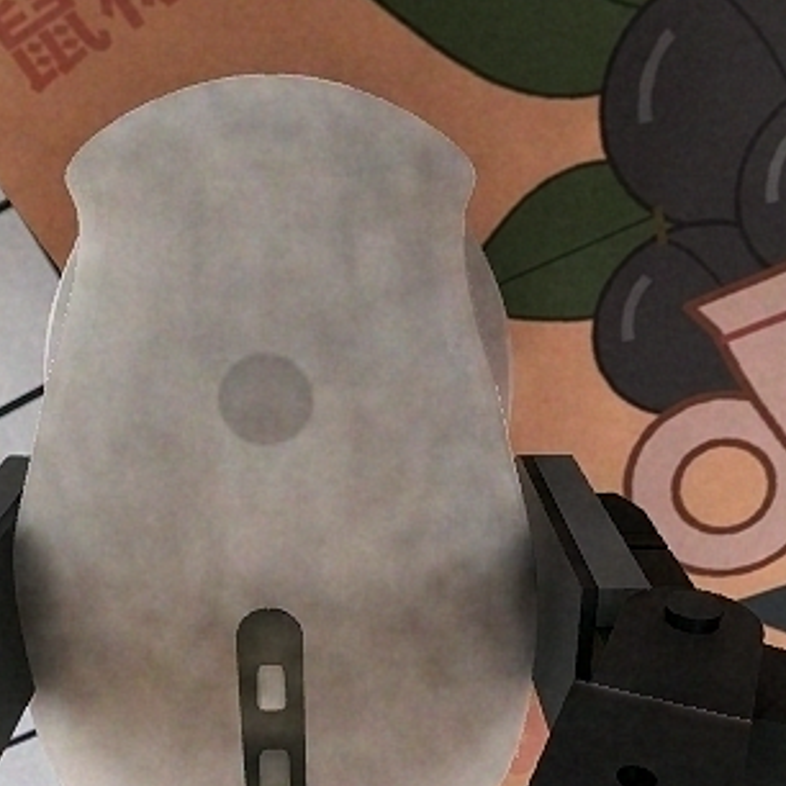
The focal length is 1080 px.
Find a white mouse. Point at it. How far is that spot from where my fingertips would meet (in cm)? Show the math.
Where the fingertips would meet: pixel (291, 531), depth ≈ 13.8 cm
White mouse: pixel (247, 530), depth ≈ 10.6 cm
Ahead = object depth - fingertip depth = 10.6 - 13.8 = -3.2 cm
Right of the fingertips ≈ -0.3 cm
Down from the fingertips ≈ -0.4 cm
Distance = √(ahead² + right² + down²) = √((-3.2)² + (-0.3)² + (-0.4)²) = 3.2 cm
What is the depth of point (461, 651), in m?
0.115
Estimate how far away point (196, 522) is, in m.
0.106
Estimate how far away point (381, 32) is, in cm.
15.6
